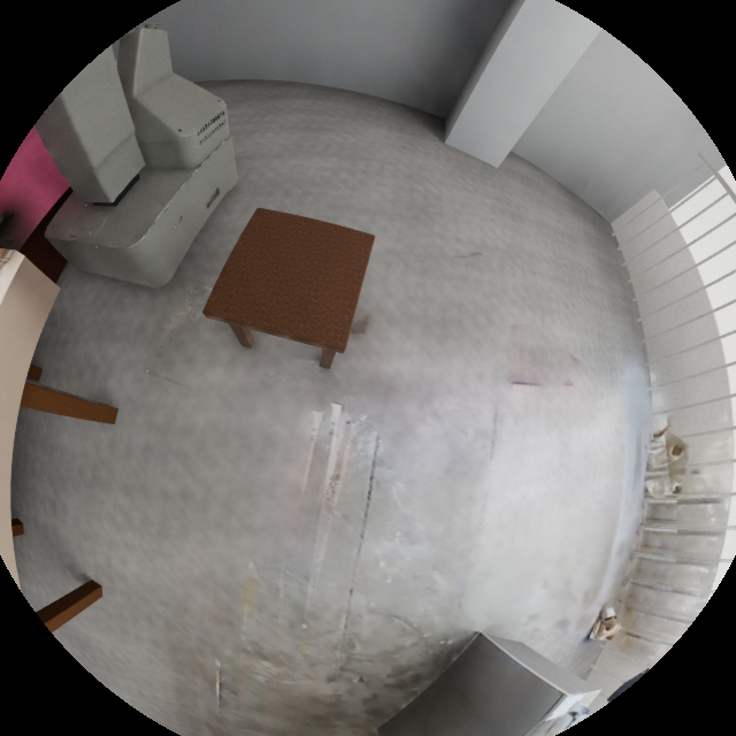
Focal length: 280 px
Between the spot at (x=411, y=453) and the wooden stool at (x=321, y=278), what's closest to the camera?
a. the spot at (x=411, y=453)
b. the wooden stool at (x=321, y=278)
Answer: b
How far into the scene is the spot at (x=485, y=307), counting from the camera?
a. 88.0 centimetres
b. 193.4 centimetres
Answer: a
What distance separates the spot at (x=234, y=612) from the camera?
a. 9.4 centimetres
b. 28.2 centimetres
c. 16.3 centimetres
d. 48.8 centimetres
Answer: d
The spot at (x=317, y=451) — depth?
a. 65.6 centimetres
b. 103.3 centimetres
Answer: a
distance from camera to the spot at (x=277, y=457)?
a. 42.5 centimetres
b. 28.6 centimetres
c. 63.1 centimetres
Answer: c
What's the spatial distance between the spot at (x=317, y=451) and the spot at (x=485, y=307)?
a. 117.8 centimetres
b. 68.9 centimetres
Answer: b
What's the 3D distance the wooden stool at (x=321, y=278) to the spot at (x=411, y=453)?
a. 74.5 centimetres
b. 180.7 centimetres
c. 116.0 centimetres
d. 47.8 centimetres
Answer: d
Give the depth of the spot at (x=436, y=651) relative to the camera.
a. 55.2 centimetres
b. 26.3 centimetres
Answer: a
